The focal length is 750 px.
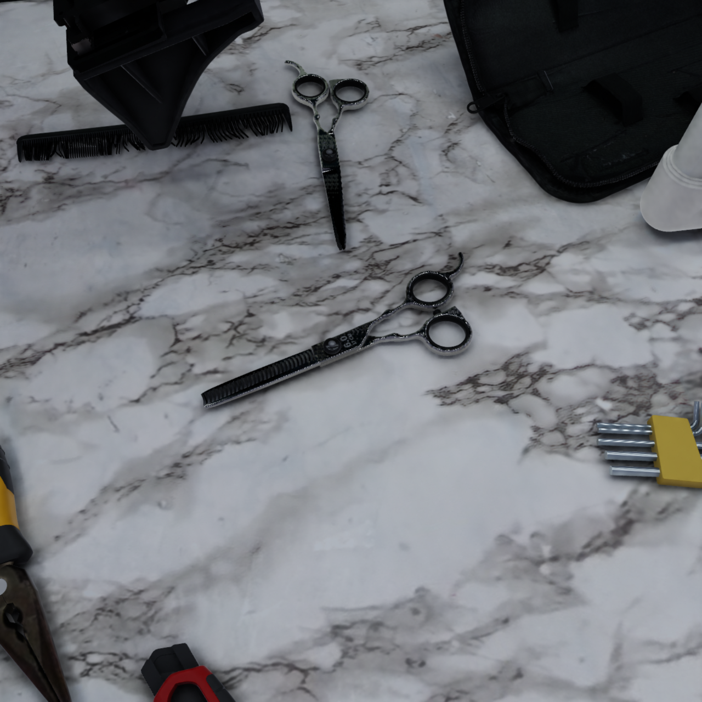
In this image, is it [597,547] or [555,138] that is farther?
[555,138]

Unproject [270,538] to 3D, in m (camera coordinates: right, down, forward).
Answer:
(-0.037, 0.087, 0.347)

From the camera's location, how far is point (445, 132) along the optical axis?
1.614 feet

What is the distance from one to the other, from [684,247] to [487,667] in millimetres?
272

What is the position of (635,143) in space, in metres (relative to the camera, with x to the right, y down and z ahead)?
(0.185, -0.134, 0.486)

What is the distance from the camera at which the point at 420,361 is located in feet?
1.31

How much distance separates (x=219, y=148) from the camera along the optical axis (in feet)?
1.57

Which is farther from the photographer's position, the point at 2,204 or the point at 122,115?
the point at 2,204

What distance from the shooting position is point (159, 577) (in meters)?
0.34

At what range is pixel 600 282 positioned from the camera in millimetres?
430

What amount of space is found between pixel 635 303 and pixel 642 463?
0.324ft

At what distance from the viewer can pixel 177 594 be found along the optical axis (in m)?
0.33

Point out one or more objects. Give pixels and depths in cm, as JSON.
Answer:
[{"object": "yellow hex key holder", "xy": [675, 436], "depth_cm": 37.0}, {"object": "silver scissors", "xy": [279, 371], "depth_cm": 38.7}, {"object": "black comb", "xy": [42, 142], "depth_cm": 47.4}]

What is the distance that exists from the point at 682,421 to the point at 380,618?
0.18 meters

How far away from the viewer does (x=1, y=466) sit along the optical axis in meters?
0.35

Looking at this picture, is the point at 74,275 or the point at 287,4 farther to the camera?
the point at 287,4

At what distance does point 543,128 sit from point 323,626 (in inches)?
13.46

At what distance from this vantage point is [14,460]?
0.36 meters
